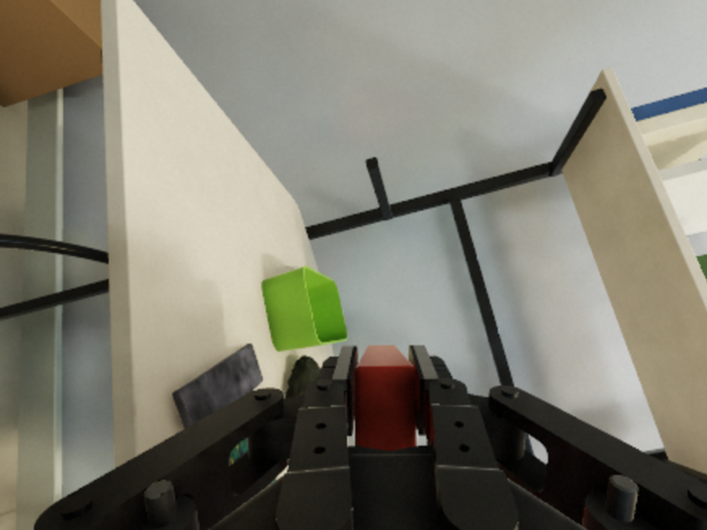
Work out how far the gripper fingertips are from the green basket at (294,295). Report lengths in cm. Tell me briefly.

Approximately 28.3 cm.

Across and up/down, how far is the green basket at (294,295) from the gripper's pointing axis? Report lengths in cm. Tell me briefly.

You'd move 9.9 cm to the left and 2.3 cm down.

